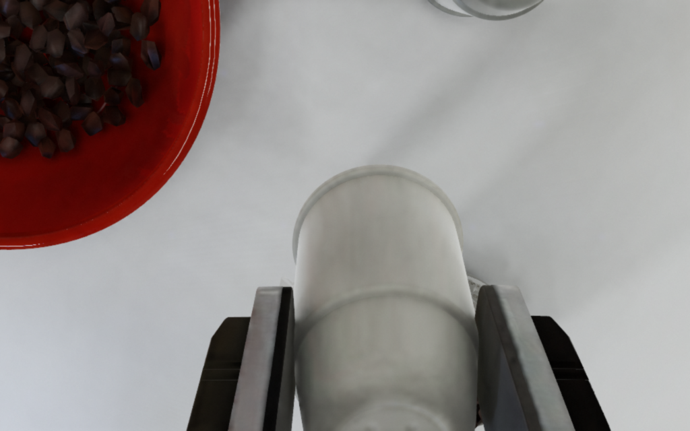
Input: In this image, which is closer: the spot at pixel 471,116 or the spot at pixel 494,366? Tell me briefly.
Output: Going with the spot at pixel 494,366.
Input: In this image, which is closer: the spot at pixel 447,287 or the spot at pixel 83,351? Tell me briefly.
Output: Going with the spot at pixel 447,287.
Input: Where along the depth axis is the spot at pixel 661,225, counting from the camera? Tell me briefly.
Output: The camera is 271 mm from the spot at pixel 661,225.
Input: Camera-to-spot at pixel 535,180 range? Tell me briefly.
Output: I'd say 263 mm.
